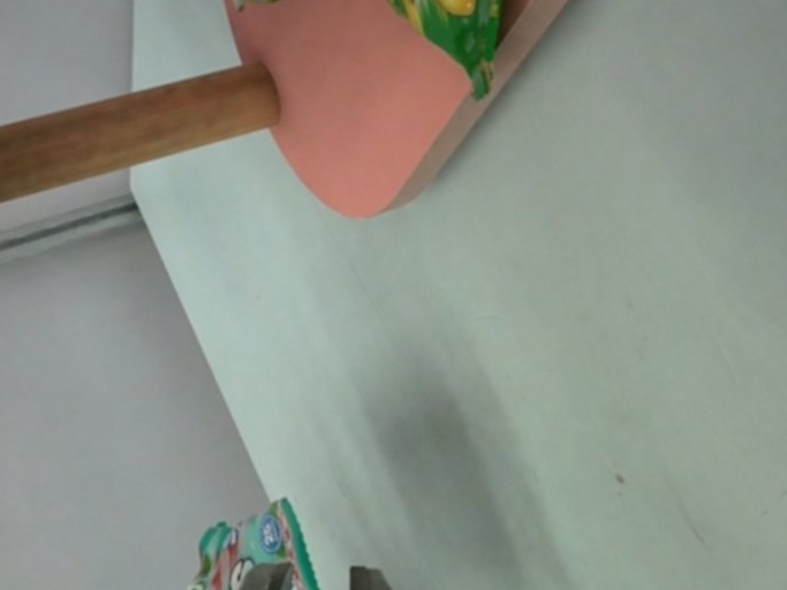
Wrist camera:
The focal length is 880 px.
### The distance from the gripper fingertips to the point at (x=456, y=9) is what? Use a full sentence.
The point at (x=456, y=9) sits 17.6 centimeters from the gripper's fingertips.

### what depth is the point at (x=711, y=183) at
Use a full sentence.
Looking through the camera, the point at (x=711, y=183) is about 23.5 centimeters away.

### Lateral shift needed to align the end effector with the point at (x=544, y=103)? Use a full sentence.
The horizontal offset in the image from the tool tip to the point at (x=544, y=103) is 6.9 centimeters right.

